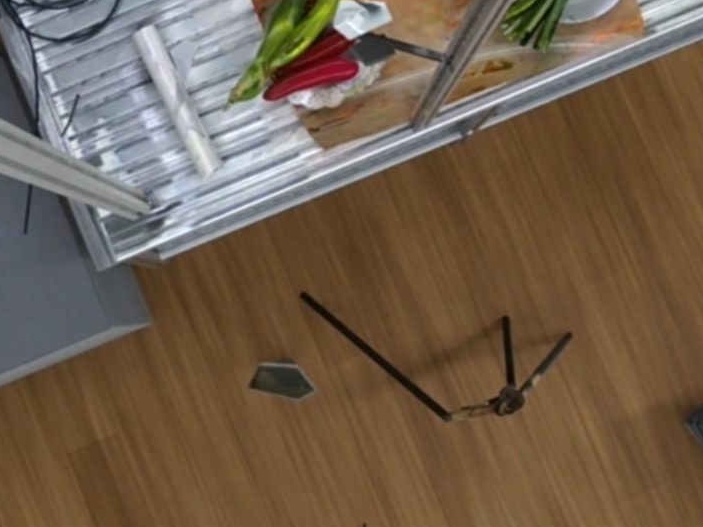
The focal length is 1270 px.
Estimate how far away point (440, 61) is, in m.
1.598
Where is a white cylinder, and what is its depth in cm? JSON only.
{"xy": [176, 102], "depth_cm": 206.8}
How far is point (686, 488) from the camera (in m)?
2.808
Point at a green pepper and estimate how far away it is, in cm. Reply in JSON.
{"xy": [325, 5], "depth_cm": 205.0}
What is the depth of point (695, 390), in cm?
282.5
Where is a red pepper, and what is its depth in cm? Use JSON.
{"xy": [303, 82], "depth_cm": 205.2}
